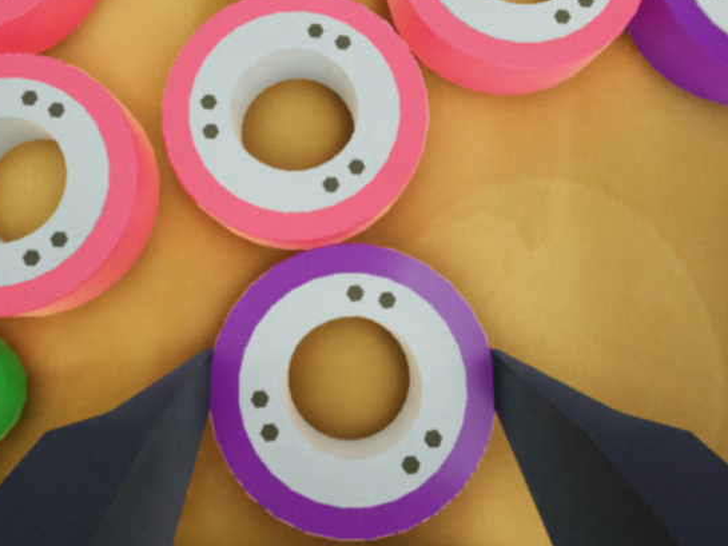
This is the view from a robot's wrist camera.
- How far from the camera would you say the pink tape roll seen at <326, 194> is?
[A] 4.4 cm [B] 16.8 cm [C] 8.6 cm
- C
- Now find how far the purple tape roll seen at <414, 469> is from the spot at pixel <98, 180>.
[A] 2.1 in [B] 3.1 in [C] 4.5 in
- B
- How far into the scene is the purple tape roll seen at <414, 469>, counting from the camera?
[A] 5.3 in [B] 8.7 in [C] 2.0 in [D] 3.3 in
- D
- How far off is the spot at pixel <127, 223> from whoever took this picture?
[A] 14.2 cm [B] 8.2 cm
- B
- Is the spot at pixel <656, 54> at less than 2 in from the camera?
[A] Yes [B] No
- B
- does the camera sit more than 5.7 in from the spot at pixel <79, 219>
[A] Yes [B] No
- B
